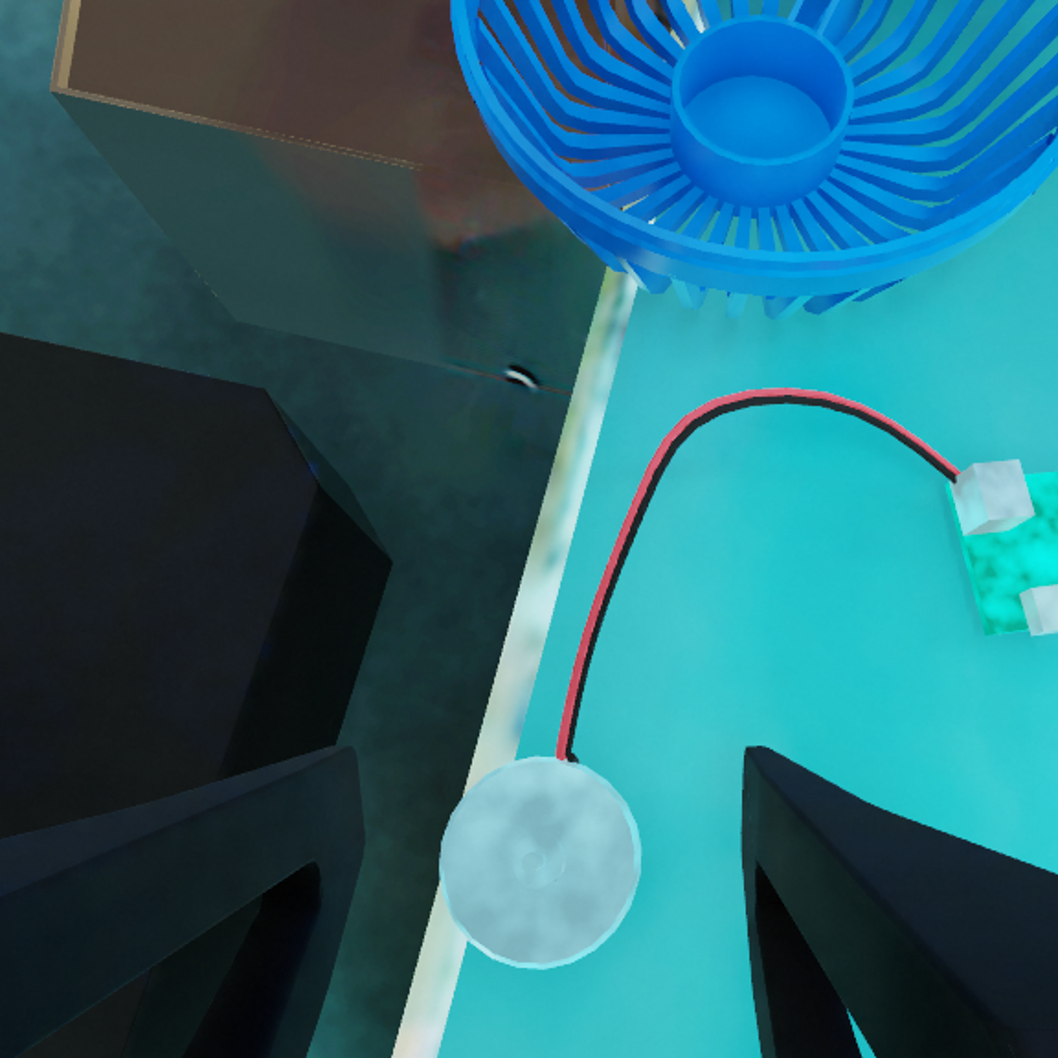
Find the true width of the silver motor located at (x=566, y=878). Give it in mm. 24 millimetres, roughly.
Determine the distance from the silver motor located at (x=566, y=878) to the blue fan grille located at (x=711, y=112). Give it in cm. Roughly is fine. Estimated: 12 centimetres.
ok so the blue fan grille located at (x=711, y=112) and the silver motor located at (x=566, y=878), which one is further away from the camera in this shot The blue fan grille, it's more distant.
